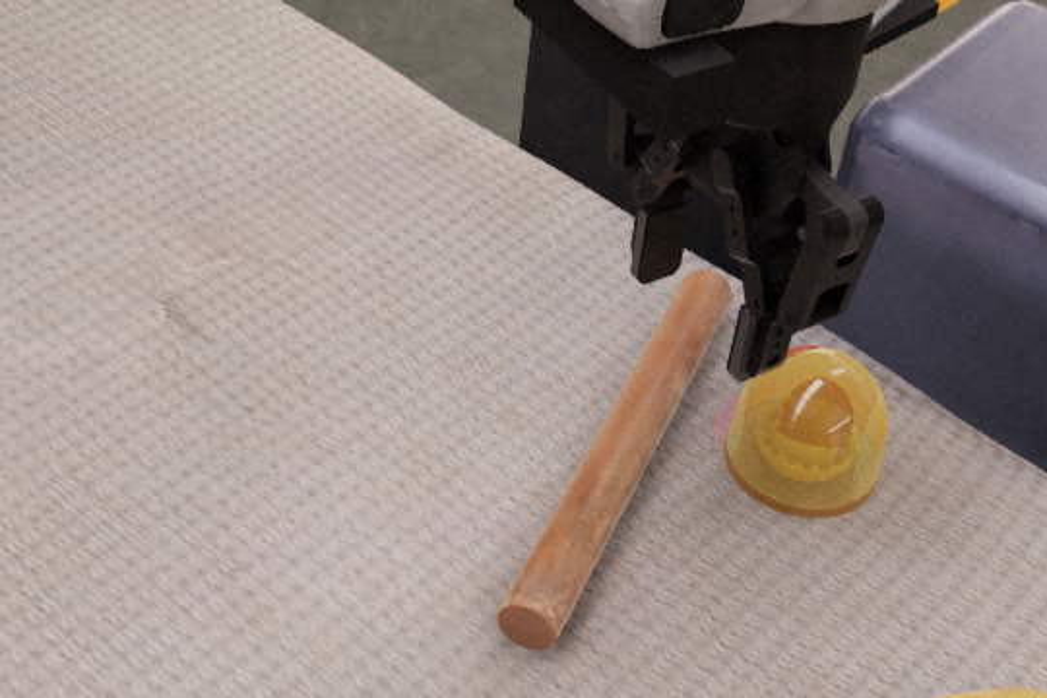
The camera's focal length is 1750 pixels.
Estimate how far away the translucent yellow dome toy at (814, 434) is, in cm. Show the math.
Physical span ≈ 7.6 cm
Edges: (744, 490), (878, 385)
Span in the image = sqrt((878 - 744)^2 + (490 - 385)^2) = 170 px
Depth = focal length * physical span / span in the image = 1750 * 7.6 / 170 = 78.2 cm
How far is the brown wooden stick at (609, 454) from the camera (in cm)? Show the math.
Physical span ≈ 2.6 cm
Edges: (591, 444), (642, 472)
Span in the image = sqrt((642 - 591)^2 + (472 - 444)^2) = 58 px
Depth = focal length * physical span / span in the image = 1750 * 2.6 / 58 = 78.4 cm
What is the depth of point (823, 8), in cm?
57.2
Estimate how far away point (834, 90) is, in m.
0.61
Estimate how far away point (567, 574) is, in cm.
71.2
